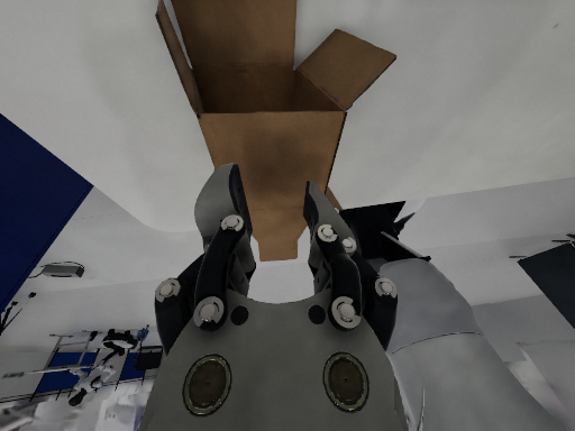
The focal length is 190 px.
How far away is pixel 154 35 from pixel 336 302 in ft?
0.630

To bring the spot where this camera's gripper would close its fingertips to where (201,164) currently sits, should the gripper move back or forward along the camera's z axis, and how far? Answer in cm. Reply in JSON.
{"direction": "forward", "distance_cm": 8.2}

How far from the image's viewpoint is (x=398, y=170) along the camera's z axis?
24.5 cm

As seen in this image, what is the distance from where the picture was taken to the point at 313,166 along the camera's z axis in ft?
0.425

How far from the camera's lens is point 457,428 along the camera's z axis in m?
0.325

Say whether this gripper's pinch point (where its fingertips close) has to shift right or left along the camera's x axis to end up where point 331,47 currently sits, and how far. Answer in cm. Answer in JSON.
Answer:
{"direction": "right", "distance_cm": 3.6}

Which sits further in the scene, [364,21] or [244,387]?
[364,21]

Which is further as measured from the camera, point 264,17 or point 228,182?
point 264,17

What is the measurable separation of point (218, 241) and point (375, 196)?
10.58 inches

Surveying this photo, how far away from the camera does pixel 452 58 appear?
15.3 cm

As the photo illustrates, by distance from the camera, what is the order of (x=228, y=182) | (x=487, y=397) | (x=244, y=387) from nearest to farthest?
(x=244, y=387) < (x=228, y=182) < (x=487, y=397)

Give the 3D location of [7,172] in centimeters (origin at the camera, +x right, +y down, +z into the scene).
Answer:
(-91.8, -14.2, 61.9)

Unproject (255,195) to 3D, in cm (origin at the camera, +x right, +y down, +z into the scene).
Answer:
(-2.5, -1.5, 14.6)

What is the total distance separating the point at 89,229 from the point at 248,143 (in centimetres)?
197.1

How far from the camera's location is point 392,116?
18.6 centimetres

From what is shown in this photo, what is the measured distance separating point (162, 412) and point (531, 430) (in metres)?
0.572

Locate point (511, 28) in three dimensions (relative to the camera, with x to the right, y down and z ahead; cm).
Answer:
(16.7, -14.0, 14.1)

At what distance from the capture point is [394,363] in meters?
0.459

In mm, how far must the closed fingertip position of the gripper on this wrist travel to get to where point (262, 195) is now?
25

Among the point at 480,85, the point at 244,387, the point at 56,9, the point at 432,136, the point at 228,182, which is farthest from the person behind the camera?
the point at 432,136

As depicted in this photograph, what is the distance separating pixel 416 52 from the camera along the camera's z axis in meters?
0.147

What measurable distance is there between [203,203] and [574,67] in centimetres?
32.8

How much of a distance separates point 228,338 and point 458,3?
23.6 cm

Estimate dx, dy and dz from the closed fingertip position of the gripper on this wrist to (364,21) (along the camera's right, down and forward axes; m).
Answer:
(0.059, -0.112, 0.003)

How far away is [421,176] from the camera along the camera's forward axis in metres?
0.260

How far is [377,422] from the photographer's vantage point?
0.049 metres

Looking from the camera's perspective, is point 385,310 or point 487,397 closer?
point 385,310
